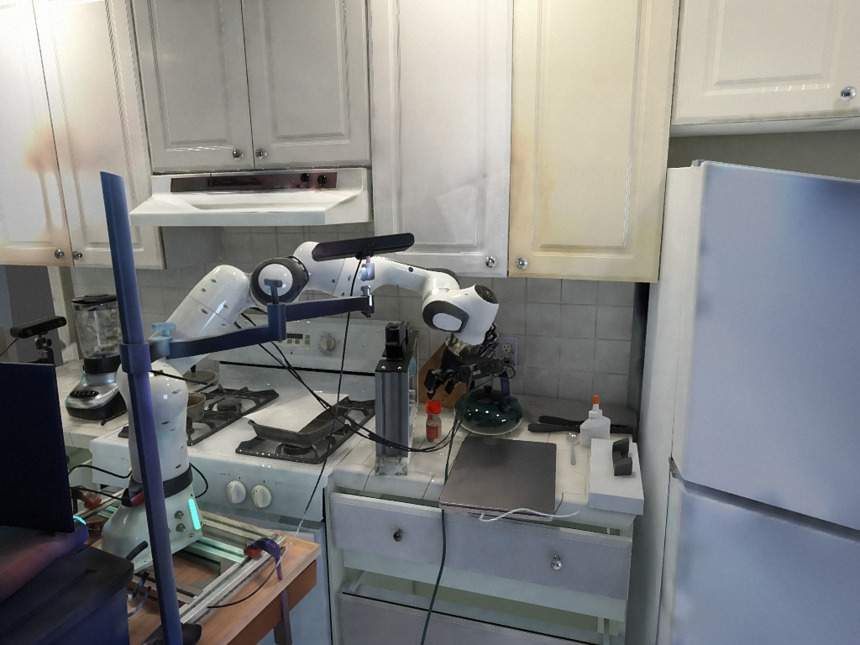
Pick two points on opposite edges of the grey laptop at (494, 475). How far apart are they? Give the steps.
True size ≈ 25.2 cm
Endpoints: (449, 472), (555, 481)
Apparent size = sqrt((555 - 449)^2 + (481 - 472)^2) = 106 px
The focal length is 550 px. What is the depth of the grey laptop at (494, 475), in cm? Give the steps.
Distance = focal length * true size / apparent size = 550 * 25.2 / 106 = 130.8 cm
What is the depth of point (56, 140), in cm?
183.7
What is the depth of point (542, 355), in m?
1.819
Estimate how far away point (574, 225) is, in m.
1.401
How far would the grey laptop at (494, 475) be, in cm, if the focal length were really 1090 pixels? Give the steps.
Distance = focal length * true size / apparent size = 1090 * 25.2 / 106 = 259.1 cm
